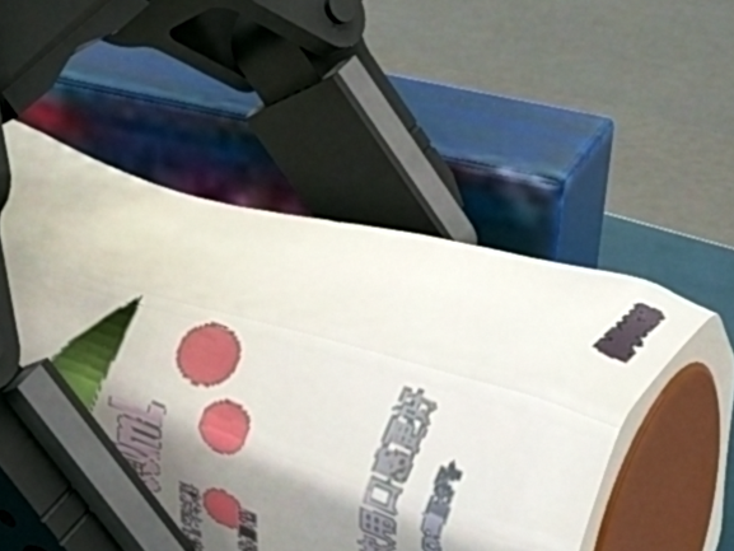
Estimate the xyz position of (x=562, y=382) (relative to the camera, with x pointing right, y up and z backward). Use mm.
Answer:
(26, -14, -308)

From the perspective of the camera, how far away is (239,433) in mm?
325

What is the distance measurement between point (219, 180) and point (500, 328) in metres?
0.105

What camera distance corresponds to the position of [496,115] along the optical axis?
1.360 ft

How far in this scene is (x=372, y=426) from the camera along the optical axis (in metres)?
0.316

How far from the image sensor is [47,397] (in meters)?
0.310

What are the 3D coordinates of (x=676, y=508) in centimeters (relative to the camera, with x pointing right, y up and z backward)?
(4.4, -3.3, -33.5)

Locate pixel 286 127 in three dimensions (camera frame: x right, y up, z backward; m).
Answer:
(-0.013, 0.023, -0.371)

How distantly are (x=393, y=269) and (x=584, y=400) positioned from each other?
0.043m

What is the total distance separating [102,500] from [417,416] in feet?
0.143

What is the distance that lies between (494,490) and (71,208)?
88 mm

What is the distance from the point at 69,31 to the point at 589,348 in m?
0.084

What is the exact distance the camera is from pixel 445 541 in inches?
12.10

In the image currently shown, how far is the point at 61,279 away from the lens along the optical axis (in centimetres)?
34.5

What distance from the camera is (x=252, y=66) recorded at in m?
0.369

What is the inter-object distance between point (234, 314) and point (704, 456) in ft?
0.232

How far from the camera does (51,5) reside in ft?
1.071

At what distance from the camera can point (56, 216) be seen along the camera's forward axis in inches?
13.94
